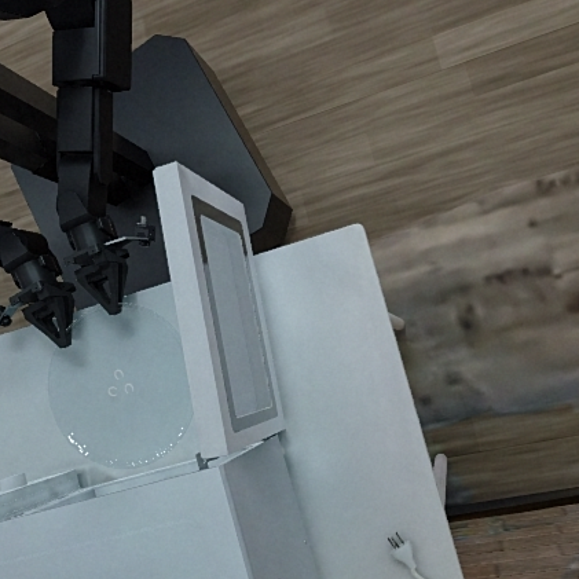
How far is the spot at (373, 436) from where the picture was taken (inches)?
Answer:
36.5in or so.
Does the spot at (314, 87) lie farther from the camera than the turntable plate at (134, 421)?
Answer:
yes
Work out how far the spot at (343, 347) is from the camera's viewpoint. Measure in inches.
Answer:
About 37.3in from the camera.
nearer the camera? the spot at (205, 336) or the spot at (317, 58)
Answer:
The nearer one is the spot at (205, 336).
